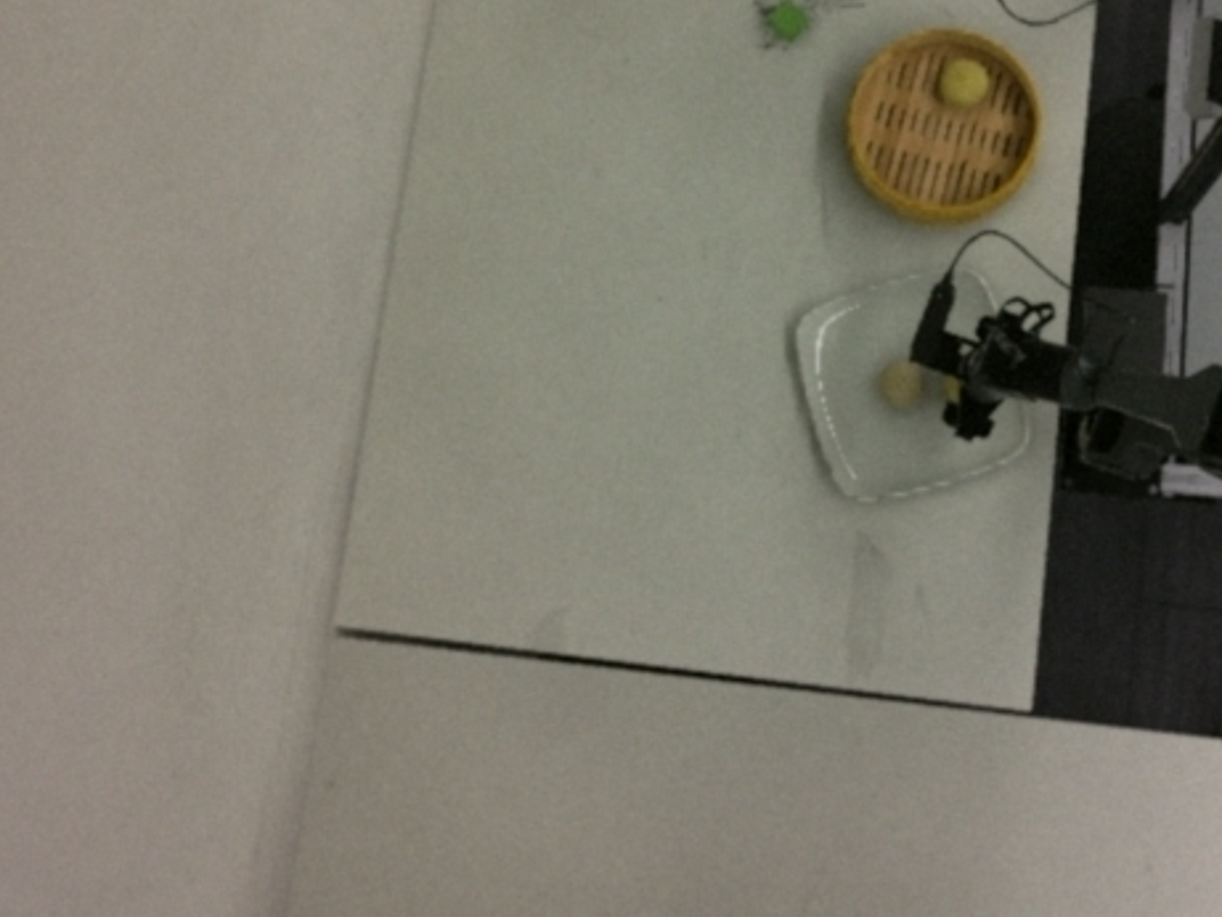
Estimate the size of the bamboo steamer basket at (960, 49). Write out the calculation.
Real size ~ 22.6 cm
Opposite edges: (944, 29), (944, 225)
Size in pixels = 225 - 29 = 196 px
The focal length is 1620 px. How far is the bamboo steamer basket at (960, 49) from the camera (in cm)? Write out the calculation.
Depth = focal length * real size / size in pixels = 1620 * 22.6 / 196 = 186.8 cm
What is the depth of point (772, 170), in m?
1.890
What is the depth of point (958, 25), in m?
1.908
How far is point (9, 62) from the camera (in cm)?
109.6
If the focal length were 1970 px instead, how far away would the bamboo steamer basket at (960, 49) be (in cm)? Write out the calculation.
Depth = focal length * real size / size in pixels = 1970 * 22.6 / 196 = 227.2 cm
